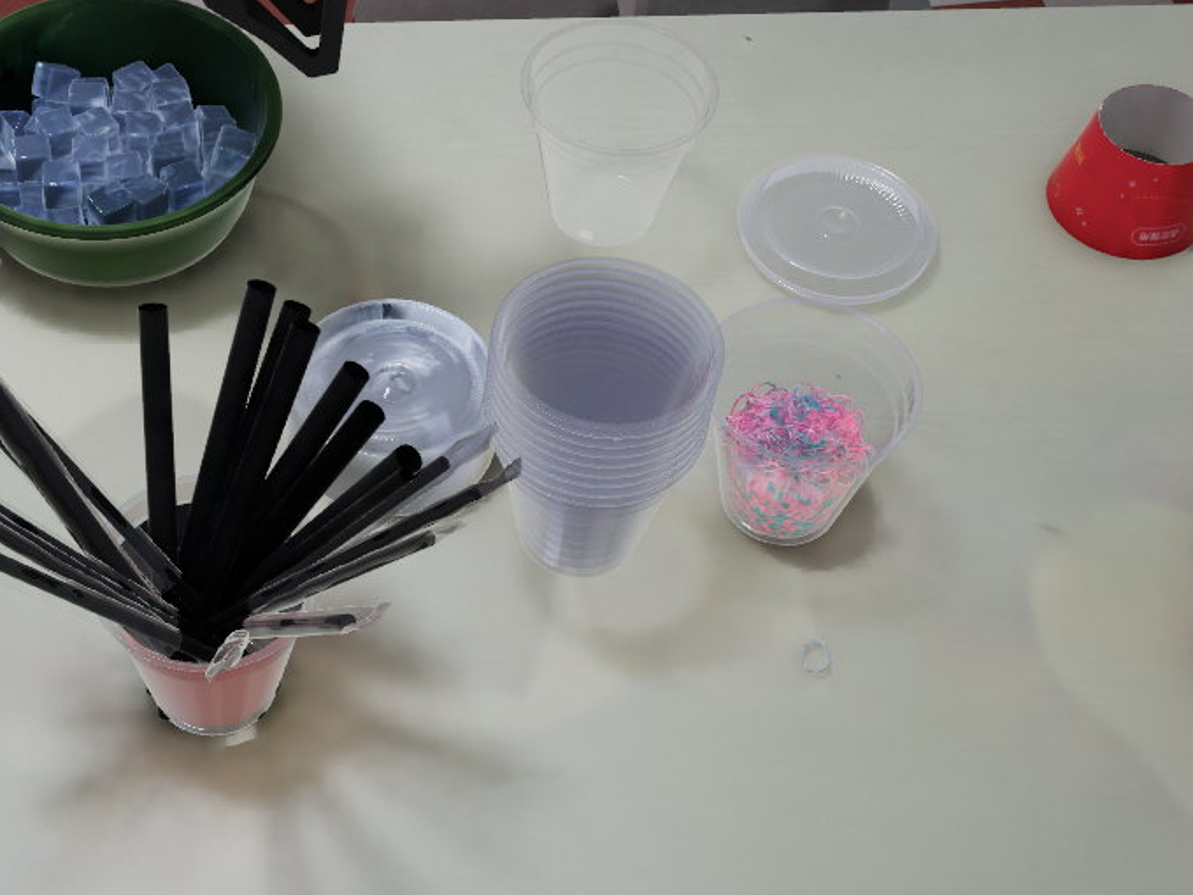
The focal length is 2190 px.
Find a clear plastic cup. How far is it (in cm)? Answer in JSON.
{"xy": [634, 162], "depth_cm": 104.9}
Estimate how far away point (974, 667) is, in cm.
96.6
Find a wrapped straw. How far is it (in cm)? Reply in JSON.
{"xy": [25, 550], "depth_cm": 82.7}
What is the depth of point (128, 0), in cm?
113.5
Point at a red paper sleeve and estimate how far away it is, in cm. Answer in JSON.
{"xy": [1157, 220], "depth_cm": 110.6}
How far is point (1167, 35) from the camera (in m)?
1.23
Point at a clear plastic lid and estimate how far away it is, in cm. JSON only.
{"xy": [844, 218], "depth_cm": 112.0}
